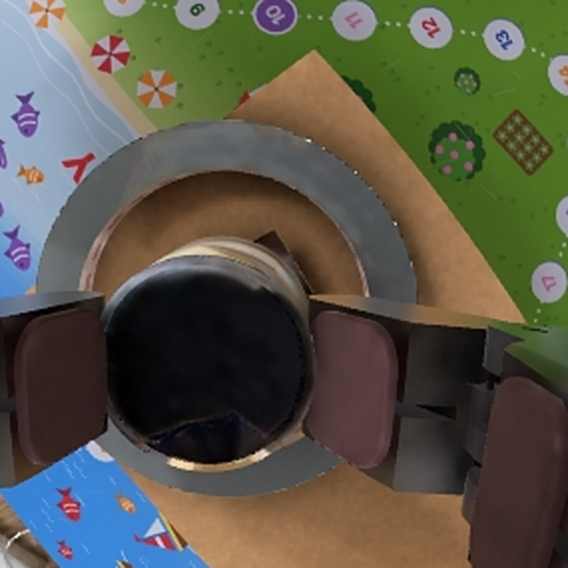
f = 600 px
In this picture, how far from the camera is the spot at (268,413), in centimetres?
The camera is 13.5 cm from the spot at (268,413).

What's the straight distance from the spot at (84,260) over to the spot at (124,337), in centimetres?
Looks like 4.7 cm.

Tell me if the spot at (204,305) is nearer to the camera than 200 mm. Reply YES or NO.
YES

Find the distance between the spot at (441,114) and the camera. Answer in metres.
Close to 0.271 m.

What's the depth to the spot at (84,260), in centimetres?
About 17.0 cm.

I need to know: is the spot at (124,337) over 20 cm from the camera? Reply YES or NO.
NO

